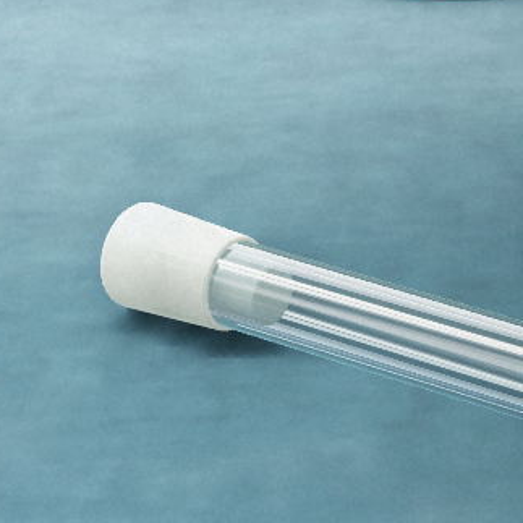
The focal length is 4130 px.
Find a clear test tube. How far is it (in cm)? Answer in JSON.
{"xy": [246, 279], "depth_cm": 68.6}
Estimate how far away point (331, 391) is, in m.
0.678
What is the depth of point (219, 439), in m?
0.668
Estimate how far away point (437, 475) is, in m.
0.649
